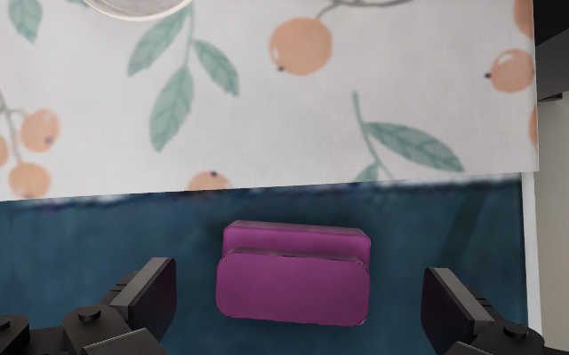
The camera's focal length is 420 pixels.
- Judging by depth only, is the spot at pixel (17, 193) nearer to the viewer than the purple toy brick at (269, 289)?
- No
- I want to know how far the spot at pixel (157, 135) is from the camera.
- 19.8 centimeters
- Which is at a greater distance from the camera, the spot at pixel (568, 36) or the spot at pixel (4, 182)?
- The spot at pixel (568, 36)
